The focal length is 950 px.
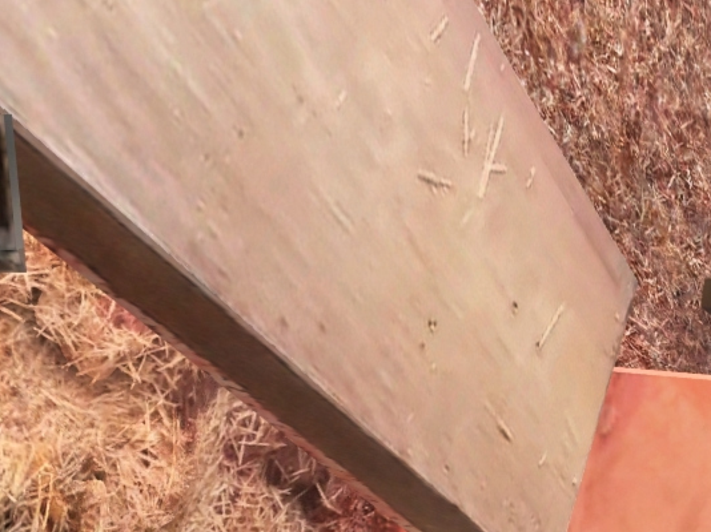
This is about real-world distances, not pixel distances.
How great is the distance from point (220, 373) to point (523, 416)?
0.15m

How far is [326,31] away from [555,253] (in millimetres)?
182

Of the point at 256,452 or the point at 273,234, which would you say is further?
the point at 256,452

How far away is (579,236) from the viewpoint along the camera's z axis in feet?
1.55

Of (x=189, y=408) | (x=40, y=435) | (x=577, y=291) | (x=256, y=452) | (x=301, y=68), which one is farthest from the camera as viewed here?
(x=256, y=452)

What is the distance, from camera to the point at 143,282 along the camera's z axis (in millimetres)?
308

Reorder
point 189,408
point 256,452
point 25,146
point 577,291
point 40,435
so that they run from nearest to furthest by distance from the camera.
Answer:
point 25,146 < point 577,291 < point 40,435 < point 189,408 < point 256,452

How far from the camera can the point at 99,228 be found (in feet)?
0.93

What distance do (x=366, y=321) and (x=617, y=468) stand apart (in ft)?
3.75

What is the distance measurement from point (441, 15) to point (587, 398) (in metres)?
0.22

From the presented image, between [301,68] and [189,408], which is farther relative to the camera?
[189,408]

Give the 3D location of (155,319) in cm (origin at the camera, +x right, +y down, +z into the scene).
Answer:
(-7.0, 1.9, 33.7)

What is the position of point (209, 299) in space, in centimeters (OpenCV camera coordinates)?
(-4.5, 1.1, 29.8)

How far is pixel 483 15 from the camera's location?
1947mm

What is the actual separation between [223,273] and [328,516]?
1357 millimetres

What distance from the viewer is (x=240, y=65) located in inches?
11.70

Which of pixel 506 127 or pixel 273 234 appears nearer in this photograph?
pixel 273 234

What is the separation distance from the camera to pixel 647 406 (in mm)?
1384

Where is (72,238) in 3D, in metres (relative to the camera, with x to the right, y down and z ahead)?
(-0.088, -0.008, 0.299)

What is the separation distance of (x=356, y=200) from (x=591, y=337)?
0.651ft

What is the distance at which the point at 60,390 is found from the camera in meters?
1.16

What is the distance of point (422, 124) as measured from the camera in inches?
14.59

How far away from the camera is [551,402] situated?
0.46 m
